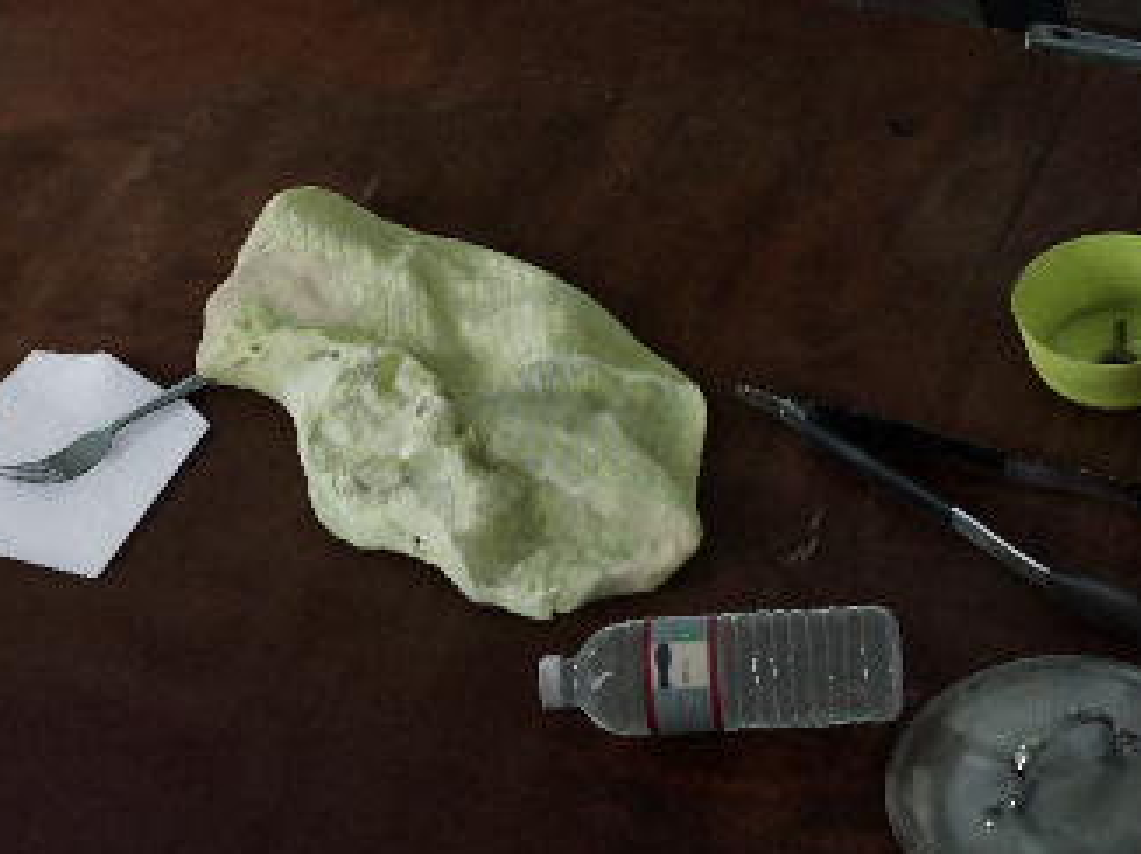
How wide is the plastic water bottle near [673, 663] from the gripper's point of view? Measure in feet.
0.2 ft
Whats the length of the plastic water bottle near [673, 663]
Measure in feet.
0.6 ft
Camera-to-white paper near [75, 530] range? Measure in feet.
8.7 ft
how far is it the yellow green towel near [439, 372] to the plastic water bottle near [673, 663]
Measure in feet.
1.1 ft
Where along the depth axis is the plastic water bottle near [673, 663], counting from the camera? Measure in feet.
8.0 ft
